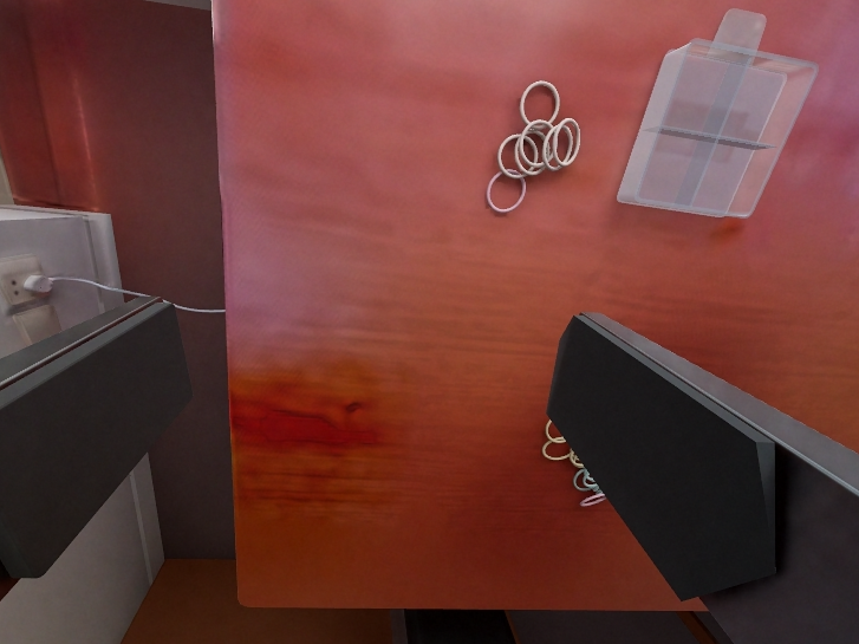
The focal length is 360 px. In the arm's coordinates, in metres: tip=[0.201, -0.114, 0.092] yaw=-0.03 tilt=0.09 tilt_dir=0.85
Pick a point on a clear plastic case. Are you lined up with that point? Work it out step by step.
Clear plastic case: at (754, 104)
Going straight down, the gripper lands at: (361, 266)
Error right in the image ≈ 0.192 m
Error up in the image ≈ 0.085 m
Image right, in the arm's axes = (cos(yaw), sin(yaw)) = (cos(-0.03), sin(-0.03)) = (1.000, -0.030)
Image up, in the arm's axes = (-sin(yaw), cos(yaw)) = (0.030, 1.000)
Move = error right · image right + error up · image up = 0.192 · (1.000, -0.030) + 0.085 · (0.030, 1.000) = (0.195, 0.079) m
Goal = tip + move = (0.201, -0.114) + (0.195, 0.079) = (0.396, -0.035) m
Distance to move = √(0.195² + 0.079²) = 0.210 m
Lined up (within 0.02 m)? 0.210 ≥ 0.02, so no
